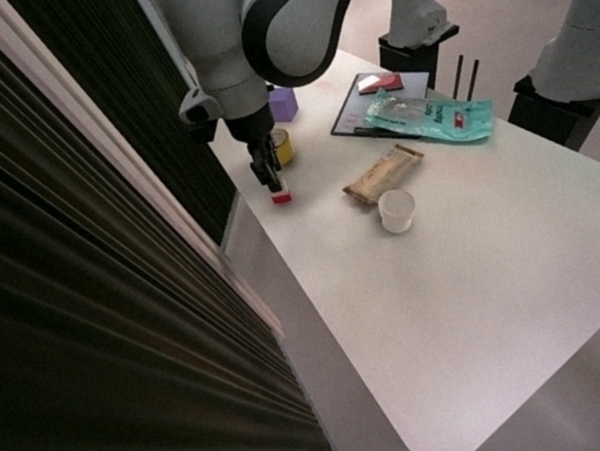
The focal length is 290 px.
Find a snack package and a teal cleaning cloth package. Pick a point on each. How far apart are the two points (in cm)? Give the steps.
Snack package: at (372, 190), depth ≈ 54.1 cm
Teal cleaning cloth package: at (403, 110), depth ≈ 68.8 cm
Offset in the image plane ≈ 21.5 cm
Depth offset = 68.8 - 54.1 = 14.7 cm
Straight-line distance = √(offset in the image plane² + depth offset²) = √(21.5² + 14.7²) = 26.0 cm
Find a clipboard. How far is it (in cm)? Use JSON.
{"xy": [382, 131], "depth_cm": 68.1}
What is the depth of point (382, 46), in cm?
101.0
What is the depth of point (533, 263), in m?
0.432
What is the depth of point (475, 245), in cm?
46.8
